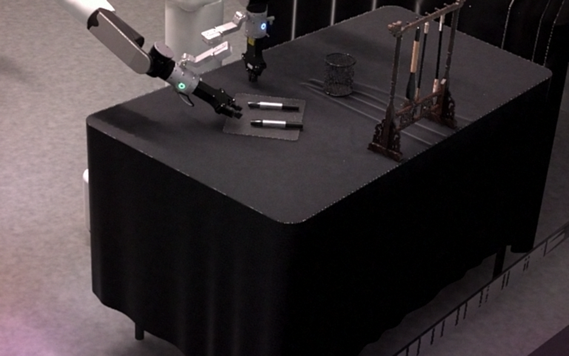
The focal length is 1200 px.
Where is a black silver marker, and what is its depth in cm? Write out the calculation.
Position in the image: (277, 106)
Endpoints: (260, 104), (299, 107)
Apparent size = sqrt((299 - 260)^2 + (107 - 104)^2) = 39 px
Physical size: about 10.5 cm
Distance = focal length * physical size / apparent size = 1200 * 10.5 / 39 = 323.1 cm
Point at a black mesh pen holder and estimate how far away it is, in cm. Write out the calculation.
Position in the image: (329, 87)
Endpoints: (338, 96), (340, 52)
Apparent size = sqrt((340 - 338)^2 + (96 - 52)^2) = 44 px
Physical size: about 12.6 cm
Distance = focal length * physical size / apparent size = 1200 * 12.6 / 44 = 343.6 cm
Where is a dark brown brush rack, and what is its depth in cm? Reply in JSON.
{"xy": [442, 116], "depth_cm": 319.7}
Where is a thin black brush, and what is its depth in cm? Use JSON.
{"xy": [425, 36], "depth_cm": 300.4}
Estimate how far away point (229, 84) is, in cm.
334.8
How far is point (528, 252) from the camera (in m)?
3.908
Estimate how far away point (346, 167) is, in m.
2.981
